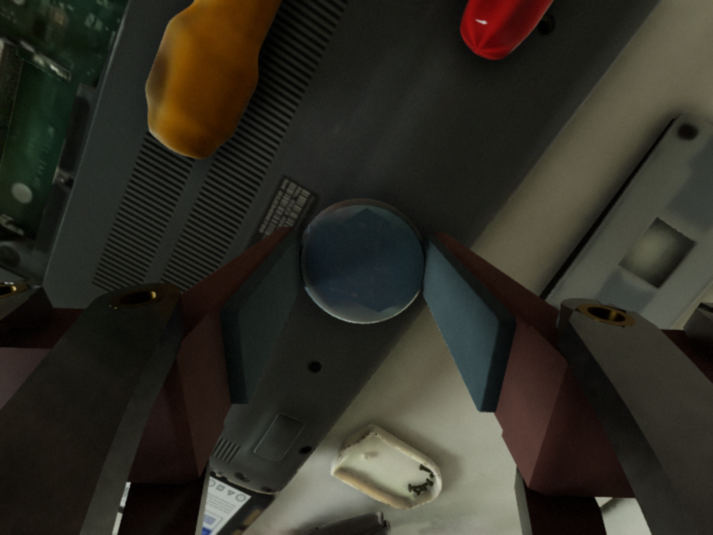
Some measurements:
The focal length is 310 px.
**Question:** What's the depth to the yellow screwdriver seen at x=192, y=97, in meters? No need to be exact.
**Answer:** I'd estimate 0.08m.

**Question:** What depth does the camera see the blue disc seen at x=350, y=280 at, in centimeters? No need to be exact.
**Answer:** 10cm, roughly.

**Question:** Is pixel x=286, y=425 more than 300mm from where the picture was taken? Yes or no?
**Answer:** no

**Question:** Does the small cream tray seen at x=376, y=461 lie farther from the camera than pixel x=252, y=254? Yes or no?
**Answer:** yes

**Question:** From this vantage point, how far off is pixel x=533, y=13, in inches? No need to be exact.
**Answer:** Looks like 3in.

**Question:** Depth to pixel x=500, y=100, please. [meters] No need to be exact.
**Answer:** Maybe 0.11m.

